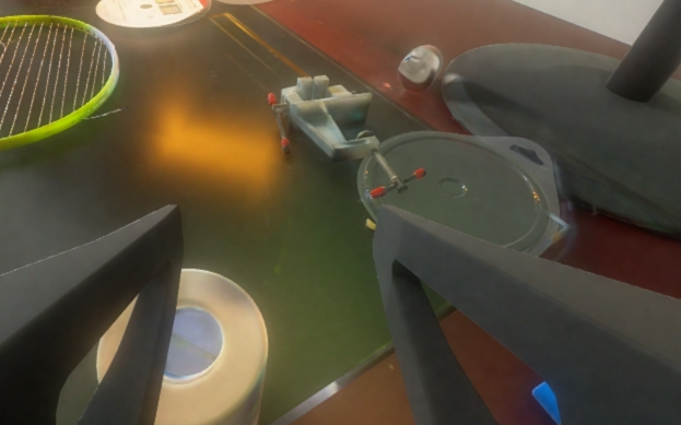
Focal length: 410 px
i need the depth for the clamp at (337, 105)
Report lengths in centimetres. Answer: Looks like 32.4 cm.
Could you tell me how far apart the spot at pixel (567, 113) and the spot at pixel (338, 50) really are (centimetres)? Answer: 21.7 cm
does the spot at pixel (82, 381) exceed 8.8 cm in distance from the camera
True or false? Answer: true
